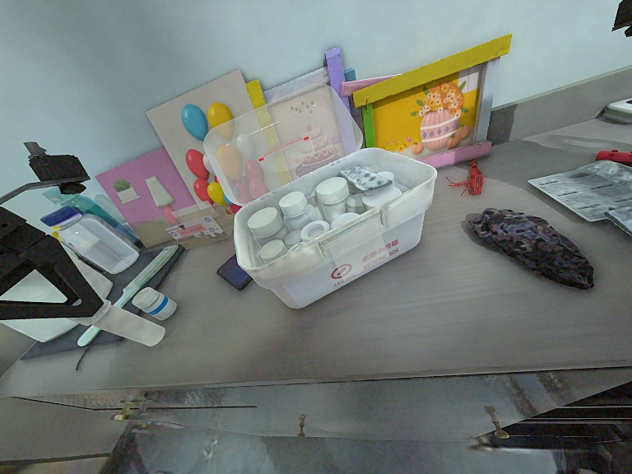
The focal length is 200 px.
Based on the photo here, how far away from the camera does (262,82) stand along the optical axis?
0.336 metres

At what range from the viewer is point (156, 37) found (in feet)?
0.992

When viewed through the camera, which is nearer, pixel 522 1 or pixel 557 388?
pixel 557 388

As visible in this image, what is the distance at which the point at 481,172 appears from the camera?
315 mm

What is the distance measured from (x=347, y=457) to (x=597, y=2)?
1.344 metres

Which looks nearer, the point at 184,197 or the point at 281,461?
the point at 184,197

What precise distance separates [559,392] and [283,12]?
552 mm

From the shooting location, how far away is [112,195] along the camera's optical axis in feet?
1.470

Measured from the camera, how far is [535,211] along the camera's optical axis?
0.778 ft

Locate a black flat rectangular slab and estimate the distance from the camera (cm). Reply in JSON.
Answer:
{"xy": [73, 335], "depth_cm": 32.6}

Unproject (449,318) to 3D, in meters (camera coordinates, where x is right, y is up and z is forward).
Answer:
(0.123, -0.076, 0.184)

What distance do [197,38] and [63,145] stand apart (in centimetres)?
37.9

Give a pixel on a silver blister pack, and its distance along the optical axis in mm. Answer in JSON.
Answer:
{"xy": [578, 188], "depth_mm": 231}

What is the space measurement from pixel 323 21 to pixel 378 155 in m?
0.210

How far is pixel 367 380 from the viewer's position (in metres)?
0.185

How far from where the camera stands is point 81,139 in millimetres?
406

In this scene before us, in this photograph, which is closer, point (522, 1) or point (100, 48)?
point (522, 1)

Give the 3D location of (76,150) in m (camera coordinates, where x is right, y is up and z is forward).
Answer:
(-0.504, 0.183, 0.421)

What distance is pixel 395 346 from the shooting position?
18.2 centimetres
